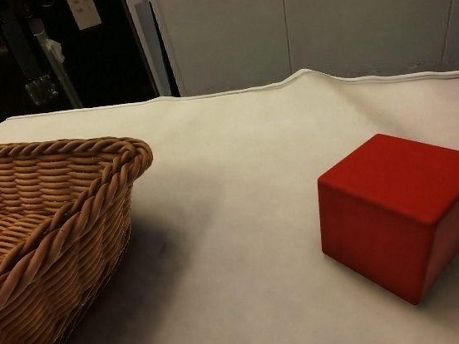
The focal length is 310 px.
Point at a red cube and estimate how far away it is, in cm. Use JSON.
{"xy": [405, 242], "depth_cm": 11.8}
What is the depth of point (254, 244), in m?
0.183
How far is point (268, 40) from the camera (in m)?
0.915
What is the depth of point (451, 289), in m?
0.136
